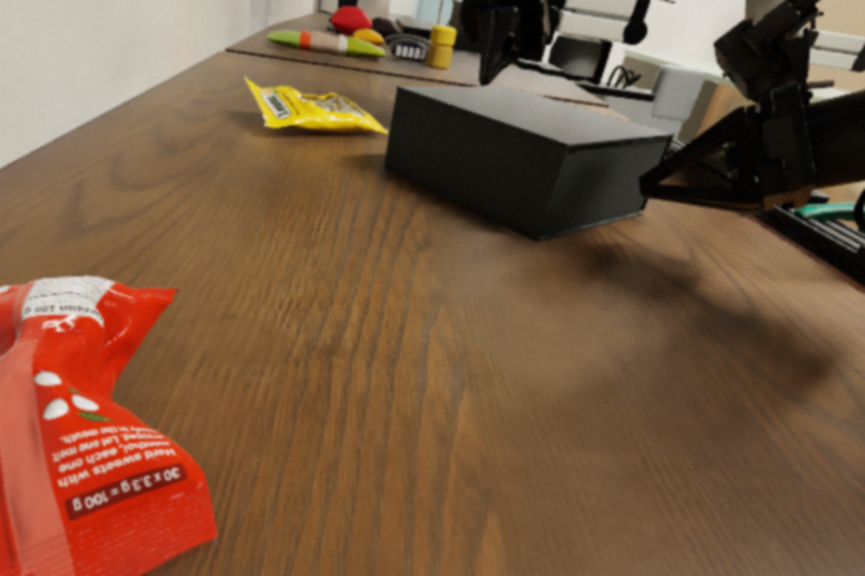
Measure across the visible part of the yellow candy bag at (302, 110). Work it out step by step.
Physical size ≈ 16.2 cm
Edges: (256, 101), (381, 125)
Size in pixels = √((381 - 256)² + (125 - 101)²) = 127 px
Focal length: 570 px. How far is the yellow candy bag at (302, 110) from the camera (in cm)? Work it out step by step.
Depth = focal length · physical size / size in pixels = 570 · 16.2 / 127 = 72.7 cm
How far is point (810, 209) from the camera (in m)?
0.583
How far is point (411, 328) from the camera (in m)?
0.337
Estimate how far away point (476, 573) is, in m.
0.201
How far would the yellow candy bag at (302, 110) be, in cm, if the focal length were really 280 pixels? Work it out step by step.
Depth = focal length · physical size / size in pixels = 280 · 16.2 / 127 = 35.7 cm
